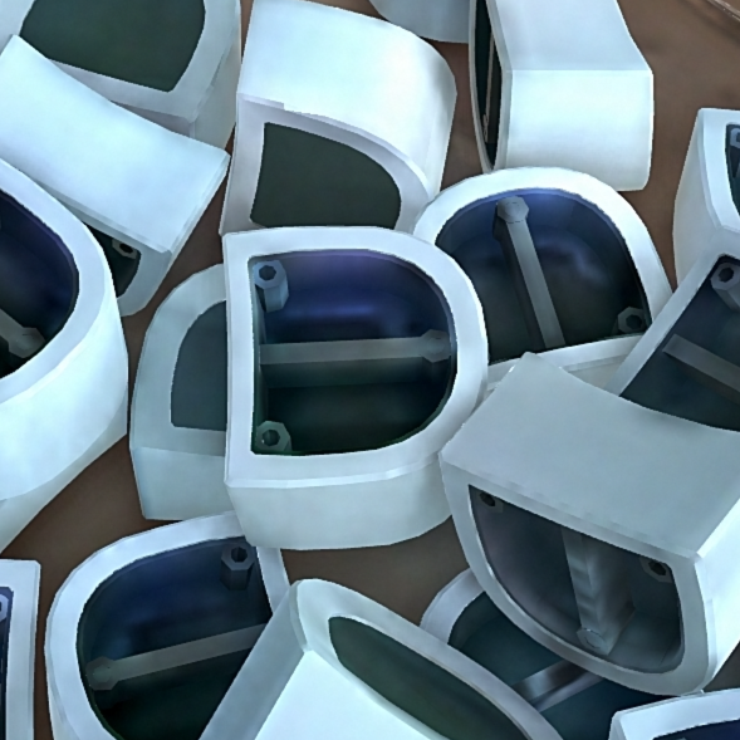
- the surface at (439, 309) depth (from camera): 29.8 cm
- nearest to cam (the surface at (285, 483)|the surface at (364, 726)): the surface at (364, 726)
- camera distance difference the surface at (174, 4) vs the surface at (343, 516): 6.9 cm
- the surface at (334, 284) range from camera: 30.7 cm
- depth to the surface at (718, 251): 31.8 cm
